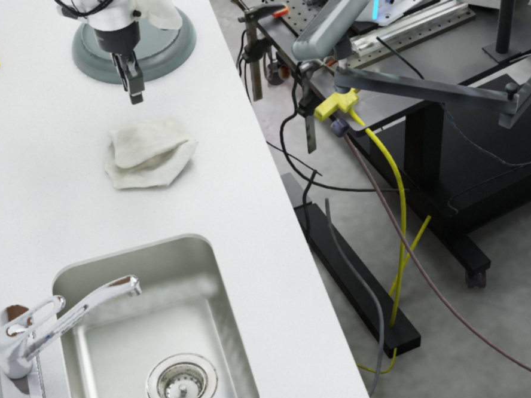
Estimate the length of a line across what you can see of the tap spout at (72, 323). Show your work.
True span ~ 24.7 cm
Opposite edges: (3, 372), (137, 278)
Apparent span = sqrt((137 - 3)**2 + (372 - 278)**2) = 164 px
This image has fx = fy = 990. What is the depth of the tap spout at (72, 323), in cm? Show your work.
Depth = focal length * true span / apparent span = 990 * 24.7 / 164 = 149.1 cm
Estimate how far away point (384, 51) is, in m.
2.049
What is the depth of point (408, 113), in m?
1.972
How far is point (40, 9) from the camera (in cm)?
205.9
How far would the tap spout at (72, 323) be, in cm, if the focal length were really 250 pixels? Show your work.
Depth = focal length * true span / apparent span = 250 * 24.7 / 164 = 37.7 cm
